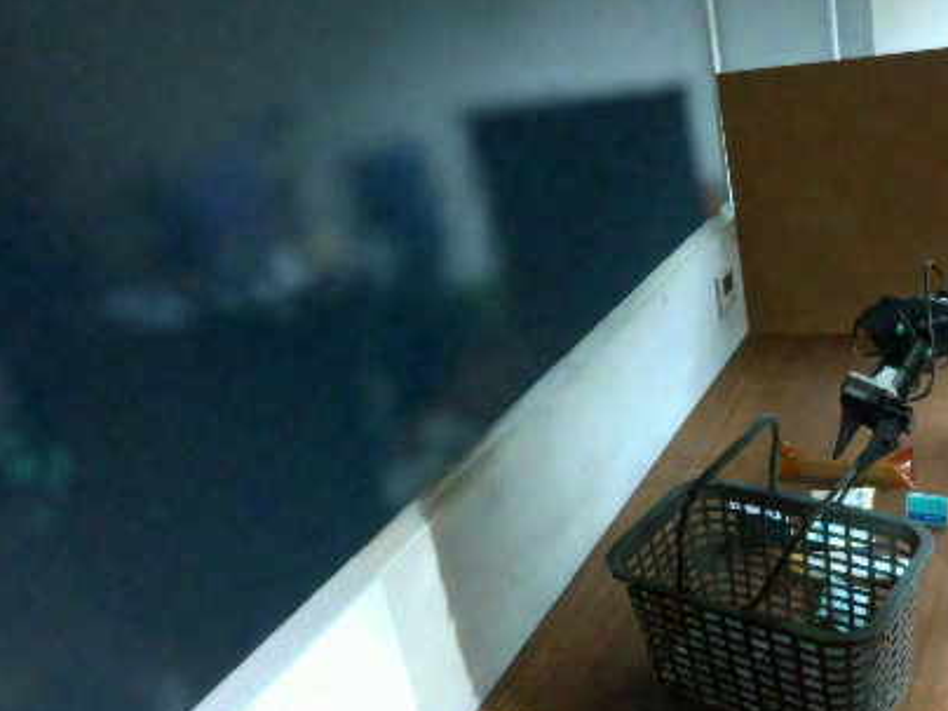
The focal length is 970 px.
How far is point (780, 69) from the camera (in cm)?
254.9
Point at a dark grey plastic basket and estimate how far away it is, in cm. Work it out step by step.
Location: (780, 693)
Edge pixels: (637, 521), (912, 641)
Size in the image = √((912 − 637)² + (641 − 521)²) = 300 px
Physical size ≈ 45.0 cm
Distance from the camera = focal length × physical size ÷ size in the image = 970 × 45.0 ÷ 300 = 145.5 cm
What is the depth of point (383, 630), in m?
1.40
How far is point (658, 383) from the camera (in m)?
2.29
